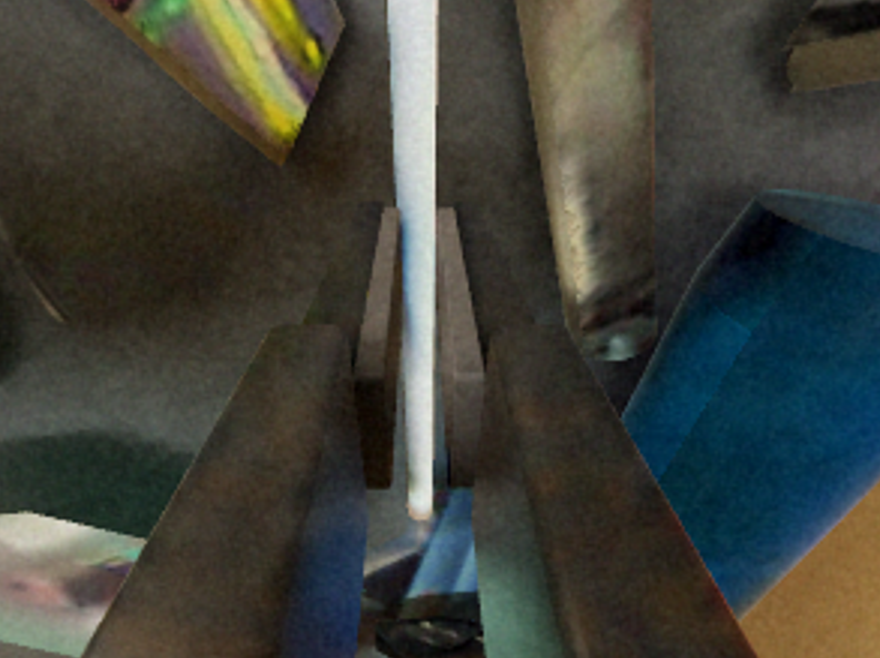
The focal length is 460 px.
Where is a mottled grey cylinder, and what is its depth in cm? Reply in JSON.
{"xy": [605, 25], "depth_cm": 11.2}
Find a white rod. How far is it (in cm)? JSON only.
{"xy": [415, 49], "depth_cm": 7.1}
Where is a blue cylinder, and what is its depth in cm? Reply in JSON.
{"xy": [809, 304], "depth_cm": 12.6}
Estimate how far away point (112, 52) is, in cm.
15.1
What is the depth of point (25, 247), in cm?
19.3
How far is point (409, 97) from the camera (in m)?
0.07
